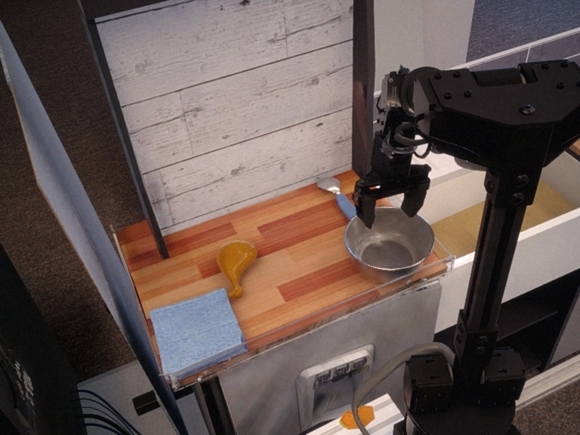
In this picture, how far from the camera is point (85, 125)? Answer: 2.04 meters.
depth from camera for the blue handled metal spoon at pixel (333, 183) Answer: 0.90 meters.
Q: distance between the blue handled metal spoon at pixel (333, 183) and point (16, 142)? Answer: 1.49 meters.
When you look at this picture and think about how far things are from the camera, which would you say is nearer, point (16, 142) or point (290, 211)? Answer: Point (290, 211).
Camera distance of point (42, 290)? Answer: 1.51 meters.
Estimate the camera's range to point (100, 350). Answer: 1.36 meters.
Where along the depth axis is point (157, 279), counting from the camera? Answer: 0.81 meters.
How far from the camera would you say point (38, 260) is? Answer: 1.58 meters.
